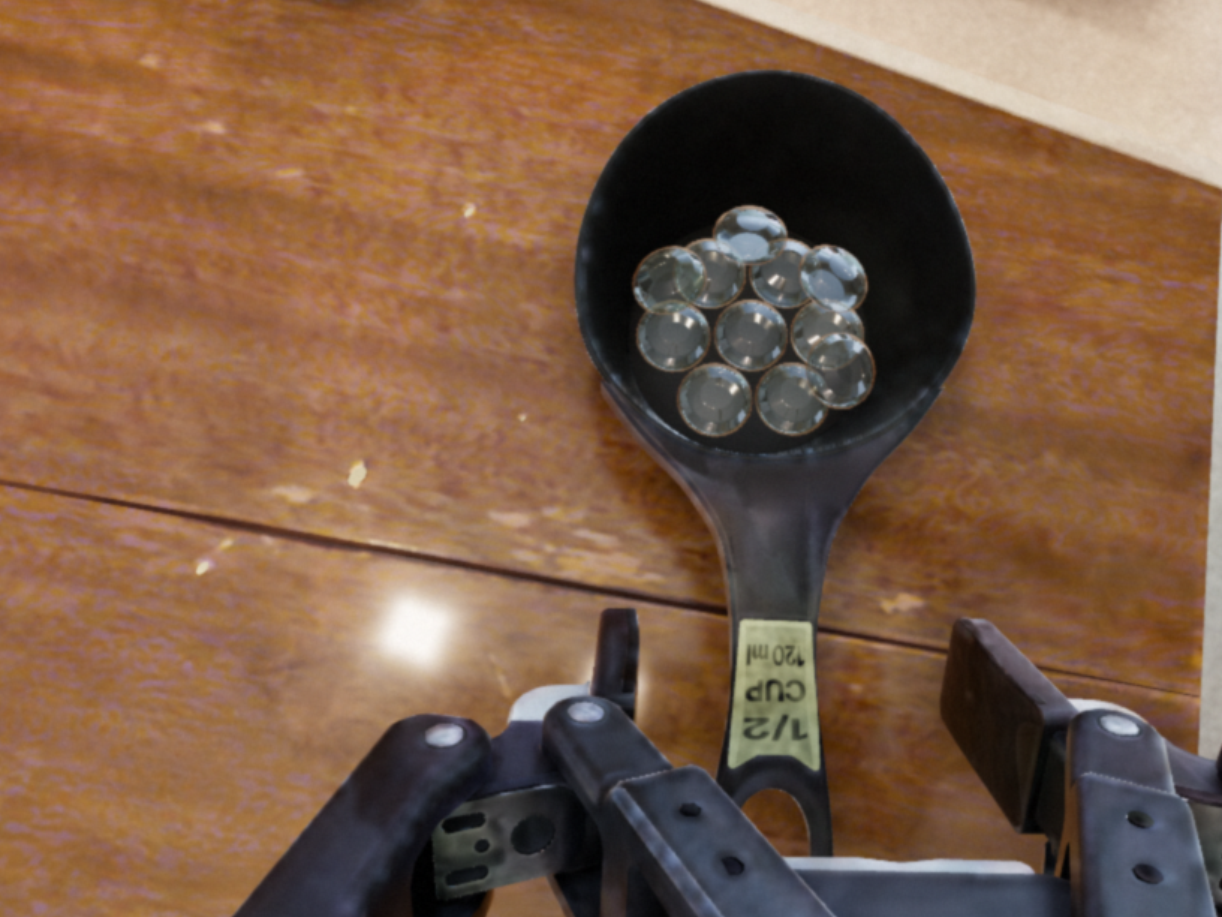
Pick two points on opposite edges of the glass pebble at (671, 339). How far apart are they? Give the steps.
Physical span ≈ 1.7 cm
Edges: (638, 343), (709, 336)
Span in the image = √((709 − 638)² + (343 − 336)²) = 71 px
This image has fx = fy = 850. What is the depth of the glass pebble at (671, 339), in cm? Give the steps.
Distance = focal length × physical span ÷ span in the image = 850 × 1.7 ÷ 71 = 20.4 cm
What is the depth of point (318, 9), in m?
0.223
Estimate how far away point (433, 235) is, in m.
0.212
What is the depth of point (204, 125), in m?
0.215
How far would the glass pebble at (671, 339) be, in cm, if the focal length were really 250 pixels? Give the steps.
Distance = focal length × physical span ÷ span in the image = 250 × 1.7 ÷ 71 = 6.0 cm
